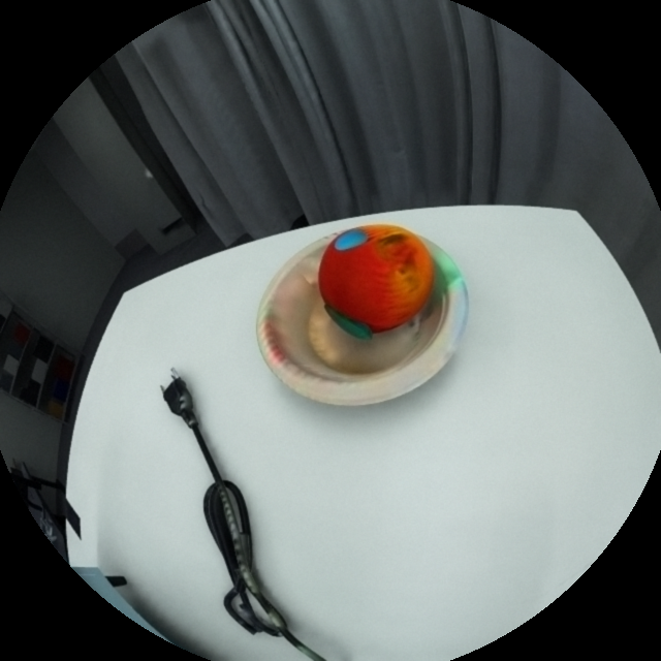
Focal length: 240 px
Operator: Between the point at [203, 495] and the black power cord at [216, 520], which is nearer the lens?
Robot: The black power cord at [216, 520]
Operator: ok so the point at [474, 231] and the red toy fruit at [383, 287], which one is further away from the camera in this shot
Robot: The point at [474, 231]
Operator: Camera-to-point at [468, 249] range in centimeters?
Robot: 21.1 centimetres
